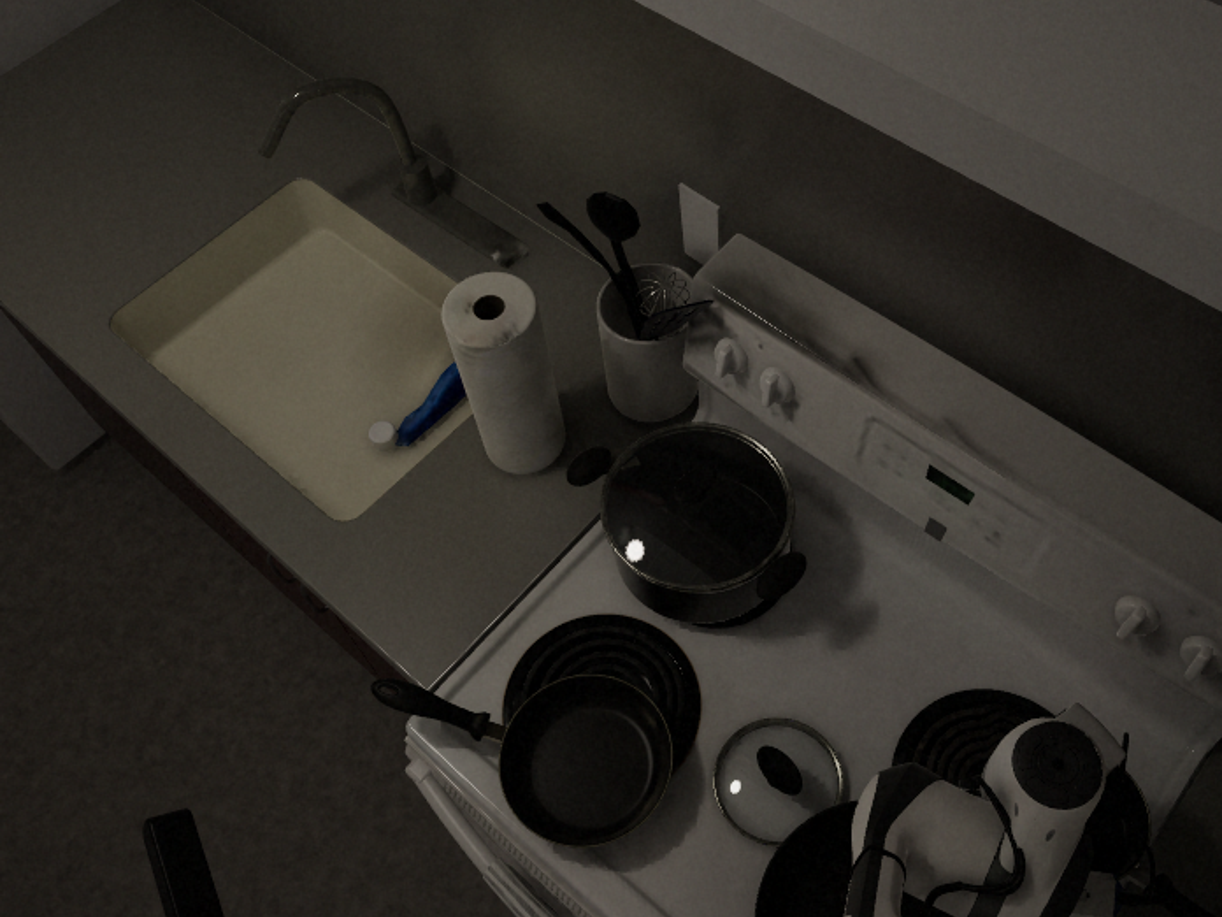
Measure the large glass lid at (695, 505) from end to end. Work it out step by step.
True span ≈ 22.8 cm
Endpoints: (600, 505), (793, 505)
Span in the image = 793 - 600 = 193 px
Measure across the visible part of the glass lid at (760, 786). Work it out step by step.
True span ≈ 14.6 cm
Endpoints: (721, 813), (826, 741)
Span in the image = √((826 - 721)² + (813 - 741)²) = 127 px
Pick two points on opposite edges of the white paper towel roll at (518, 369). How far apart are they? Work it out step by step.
True span ≈ 10.8 cm
Endpoints: (463, 382), (550, 363)
Span in the image = √((550 - 463)² + (382 - 363)²) = 89 px
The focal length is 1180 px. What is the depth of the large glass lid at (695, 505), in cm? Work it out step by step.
Distance = focal length · true span / span in the image = 1180 · 22.8 / 193 = 139.4 cm
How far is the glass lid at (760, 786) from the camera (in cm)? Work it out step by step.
Distance = focal length · true span / span in the image = 1180 · 14.6 / 127 = 135.7 cm
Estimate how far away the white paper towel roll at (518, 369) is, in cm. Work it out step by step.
Distance = focal length · true span / span in the image = 1180 · 10.8 / 89 = 143.2 cm
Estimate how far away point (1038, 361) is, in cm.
123.2
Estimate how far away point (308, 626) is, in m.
2.471
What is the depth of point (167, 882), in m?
0.910
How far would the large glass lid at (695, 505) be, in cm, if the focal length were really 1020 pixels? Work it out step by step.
Distance = focal length · true span / span in the image = 1020 · 22.8 / 193 = 120.5 cm
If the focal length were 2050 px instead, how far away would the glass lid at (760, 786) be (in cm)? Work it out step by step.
Distance = focal length · true span / span in the image = 2050 · 14.6 / 127 = 235.7 cm
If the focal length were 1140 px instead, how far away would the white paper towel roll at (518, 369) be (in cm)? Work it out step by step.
Distance = focal length · true span / span in the image = 1140 · 10.8 / 89 = 138.3 cm
